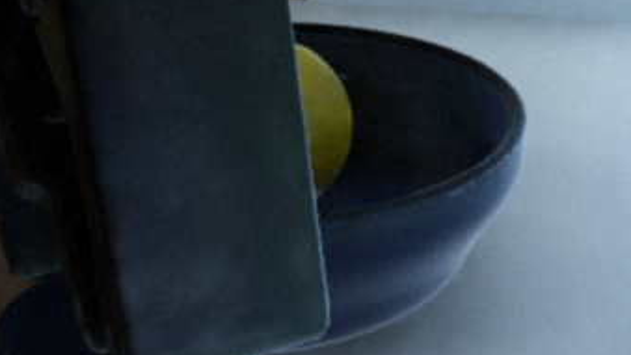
**I'd like the distance from the camera to the point at (244, 10). Reply in plain English.**
Somewhere near 153 mm.

**Is the distance from the camera to the point at (572, 17) greater than the distance to the point at (306, 56)? Answer yes or no.**
Yes

**closer one? the point at (553, 19) / the point at (475, 223)
Reply in plain English.**
the point at (475, 223)

